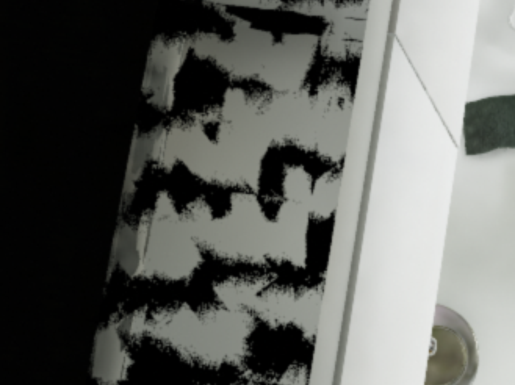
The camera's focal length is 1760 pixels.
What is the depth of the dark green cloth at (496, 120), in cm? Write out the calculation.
Actual size ≈ 11.9 cm
Edge pixels: (493, 95), (500, 148)
Apparent size = √((500 − 493)² + (148 − 95)²) = 53 px
Depth = focal length × actual size ÷ apparent size = 1760 × 11.9 ÷ 53 = 395.2 cm
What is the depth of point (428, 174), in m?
2.783
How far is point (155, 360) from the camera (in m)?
2.155
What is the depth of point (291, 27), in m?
2.392
